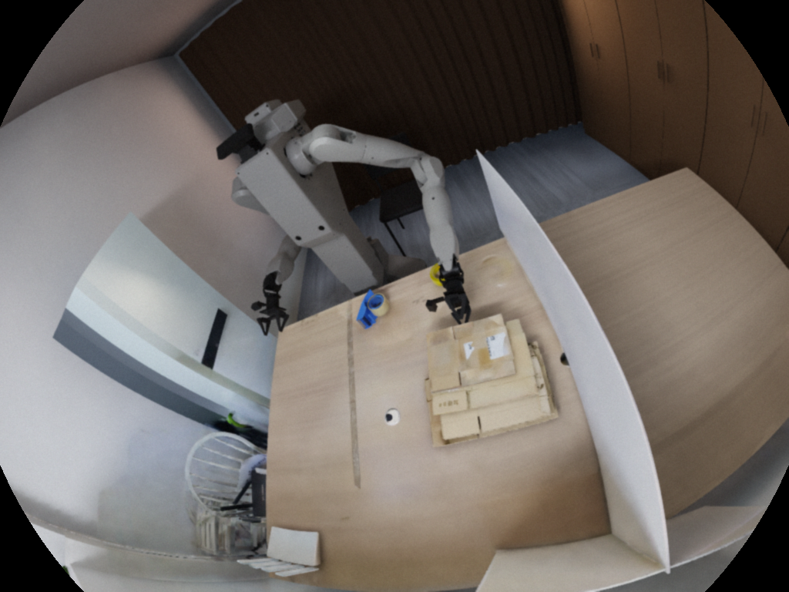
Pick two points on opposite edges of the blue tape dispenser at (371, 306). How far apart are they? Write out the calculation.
Real size ≈ 15.5 cm
Opposite edges: (357, 321), (383, 295)
Size in pixels = sqrt((383 - 357)^2 + (321 - 295)^2) = 37 px
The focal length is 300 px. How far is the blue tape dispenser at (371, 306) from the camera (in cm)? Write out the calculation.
Depth = focal length * real size / size in pixels = 300 * 15.5 / 37 = 125.7 cm
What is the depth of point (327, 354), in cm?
122.5
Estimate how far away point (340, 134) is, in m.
0.96
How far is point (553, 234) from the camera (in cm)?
107.9
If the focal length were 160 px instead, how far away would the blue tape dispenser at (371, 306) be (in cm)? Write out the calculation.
Depth = focal length * real size / size in pixels = 160 * 15.5 / 37 = 67.0 cm
